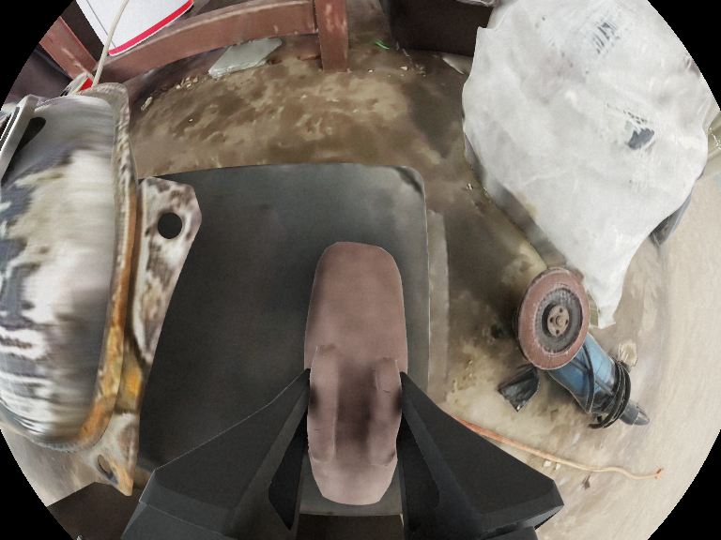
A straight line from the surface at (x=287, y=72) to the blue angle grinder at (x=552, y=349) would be 58.5 centimetres long.
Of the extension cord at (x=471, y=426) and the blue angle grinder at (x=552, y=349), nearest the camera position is the blue angle grinder.
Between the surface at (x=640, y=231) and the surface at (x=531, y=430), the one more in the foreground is the surface at (x=640, y=231).
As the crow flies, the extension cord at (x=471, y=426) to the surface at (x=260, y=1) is 69.0 centimetres.
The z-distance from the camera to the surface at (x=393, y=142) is 37.2 centimetres.
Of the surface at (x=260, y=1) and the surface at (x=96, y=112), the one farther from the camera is the surface at (x=260, y=1).
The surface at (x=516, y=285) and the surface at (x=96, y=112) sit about 47.0 centimetres from each other.
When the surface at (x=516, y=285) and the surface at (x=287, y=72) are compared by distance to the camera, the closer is the surface at (x=516, y=285).
